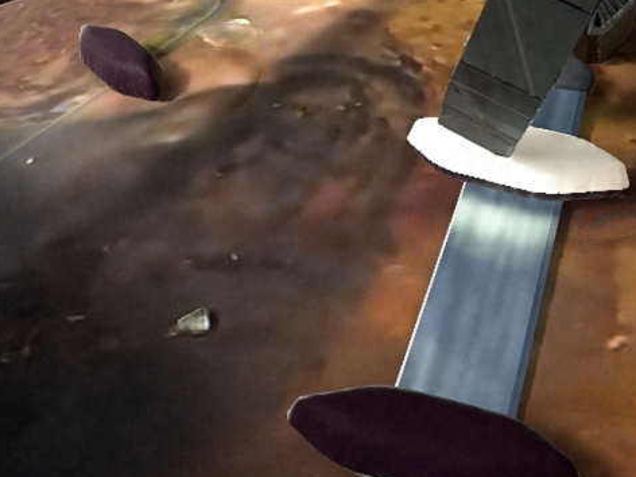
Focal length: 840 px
What's the distance from my viewpoint to the large steel knife located at (500, 274) (cm)? No need to be exact. Leave out the unit. Answer: 27
What's the distance from my viewpoint to the spot at pixel (293, 336) (cm)? No need to be exact. Leave out the unit. Answer: 27
What's the distance from my viewpoint to the spot at pixel (402, 309) (cm)? No need to be exact. Leave out the unit. Answer: 27
What's the distance from my viewpoint to the spot at pixel (330, 412) (cm)? No need to be exact. Leave out the unit. Answer: 22
What's the distance from my viewpoint to the spot at pixel (206, 295) (cm)? No need to be exact. Leave out the unit. Answer: 28
What's the distance from my viewpoint to the spot at pixel (545, 351) (cm)? No need to be exact. Leave out the unit. Answer: 25
